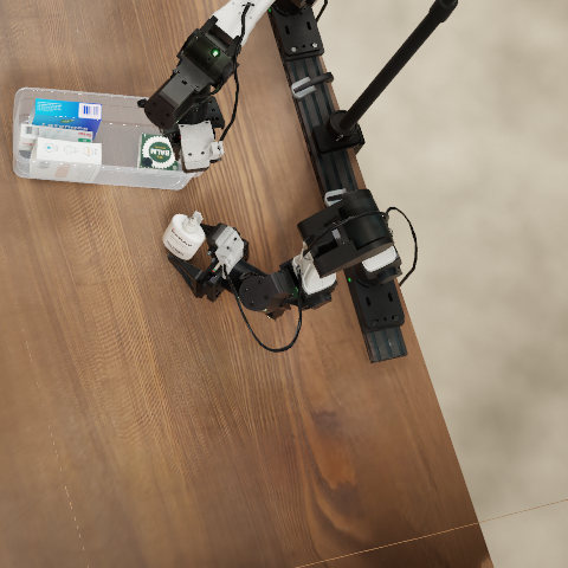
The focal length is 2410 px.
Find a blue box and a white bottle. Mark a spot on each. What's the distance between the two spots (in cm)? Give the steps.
Blue box: at (90, 118), depth ≈ 396.5 cm
White bottle: at (176, 245), depth ≈ 397.2 cm
Gap in the image plane ≈ 25.2 cm
Depth gap = 397.2 − 396.5 = 0.7 cm
Distance = √(gap in the image plane² + depth gap²) = √(25.2² + 0.7²) = 25.2 cm
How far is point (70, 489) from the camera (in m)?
3.849
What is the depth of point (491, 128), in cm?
504.3
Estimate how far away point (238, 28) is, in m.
3.678
